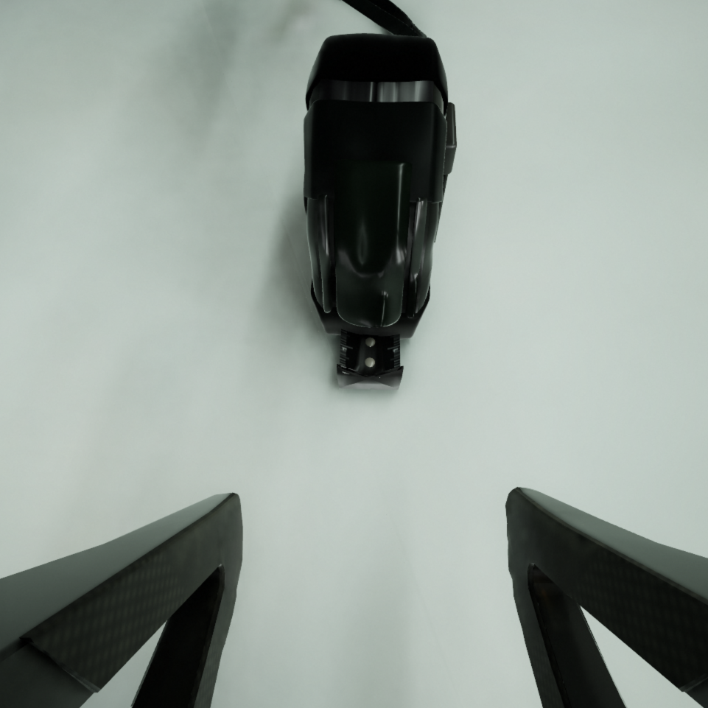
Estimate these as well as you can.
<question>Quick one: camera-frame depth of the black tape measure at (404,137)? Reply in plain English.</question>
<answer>From the lens, the black tape measure at (404,137) is about 13.9 cm away.</answer>
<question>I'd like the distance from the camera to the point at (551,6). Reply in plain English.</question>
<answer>The estimated depth of the point at (551,6) from the camera is 30.0 cm.</answer>
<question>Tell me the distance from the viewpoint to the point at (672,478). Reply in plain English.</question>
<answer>Looking through the camera, the point at (672,478) is about 17.2 cm away.</answer>
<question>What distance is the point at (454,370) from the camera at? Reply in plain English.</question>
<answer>The point at (454,370) appears at a camera distance of 19.2 cm.</answer>
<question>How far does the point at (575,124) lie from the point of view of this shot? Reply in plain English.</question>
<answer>The image puts the point at (575,124) at a depth of 25.2 cm.</answer>
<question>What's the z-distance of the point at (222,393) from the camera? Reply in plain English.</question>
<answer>The point at (222,393) lies at roughly 19.0 cm from the camera.</answer>
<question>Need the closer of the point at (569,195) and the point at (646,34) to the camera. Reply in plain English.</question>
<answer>Comparing the point at (569,195) with the point at (646,34), the nearer to the camera is the point at (569,195).</answer>
